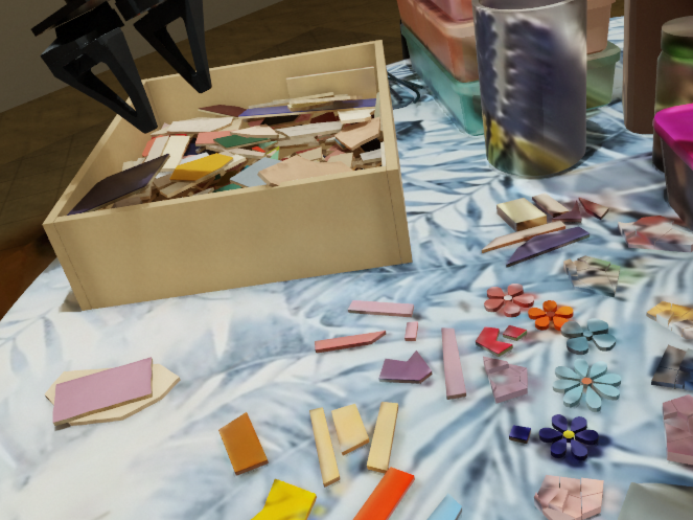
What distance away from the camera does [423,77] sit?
0.944m

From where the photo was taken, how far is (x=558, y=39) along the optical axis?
0.627m

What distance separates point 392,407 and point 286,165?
0.755 ft

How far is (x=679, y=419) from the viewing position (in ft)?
1.408

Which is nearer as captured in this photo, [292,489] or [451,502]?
[451,502]

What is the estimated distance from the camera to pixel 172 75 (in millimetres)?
869

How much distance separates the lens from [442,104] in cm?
88.0

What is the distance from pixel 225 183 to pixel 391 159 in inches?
9.00

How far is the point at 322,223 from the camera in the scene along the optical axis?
0.598 meters

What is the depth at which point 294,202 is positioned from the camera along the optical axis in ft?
1.928

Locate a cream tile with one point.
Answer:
[163,380]

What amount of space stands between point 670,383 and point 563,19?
1.062 feet

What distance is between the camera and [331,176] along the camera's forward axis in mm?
580

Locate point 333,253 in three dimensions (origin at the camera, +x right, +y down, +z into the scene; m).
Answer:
(-0.010, -0.005, 0.614)

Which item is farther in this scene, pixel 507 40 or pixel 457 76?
pixel 457 76

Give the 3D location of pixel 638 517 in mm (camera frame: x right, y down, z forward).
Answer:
(140, 124, 357)

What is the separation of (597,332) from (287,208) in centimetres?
25.0

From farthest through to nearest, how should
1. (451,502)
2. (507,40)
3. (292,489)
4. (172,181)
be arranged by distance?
(172,181) > (507,40) > (292,489) > (451,502)
